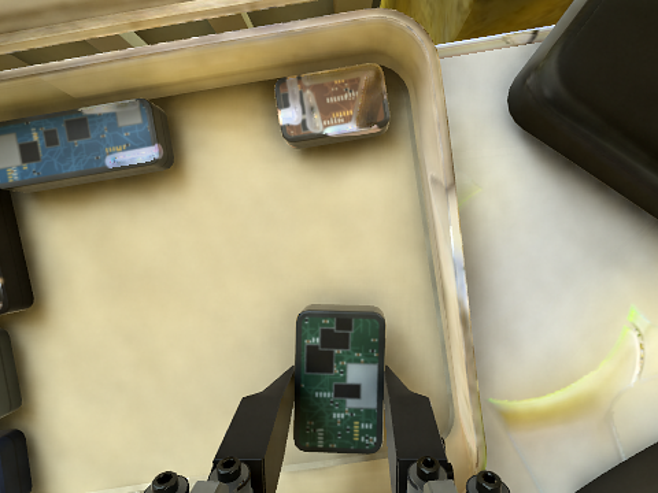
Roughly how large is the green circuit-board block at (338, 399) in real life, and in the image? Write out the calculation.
Real span ~ 5.5 cm
Edges: (337, 452), (341, 305)
Span in pixels = sqrt((341 - 337)**2 + (452 - 305)**2) = 147 px
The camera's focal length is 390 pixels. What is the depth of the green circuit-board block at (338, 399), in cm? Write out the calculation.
Distance = focal length * real span / span in pixels = 390 * 5.5 / 147 = 14.6 cm
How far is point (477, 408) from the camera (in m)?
0.148
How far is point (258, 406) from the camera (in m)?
0.118
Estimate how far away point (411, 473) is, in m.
0.091
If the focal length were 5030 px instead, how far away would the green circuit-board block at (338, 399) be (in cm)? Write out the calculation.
Distance = focal length * real span / span in pixels = 5030 * 5.5 / 147 = 188.2 cm
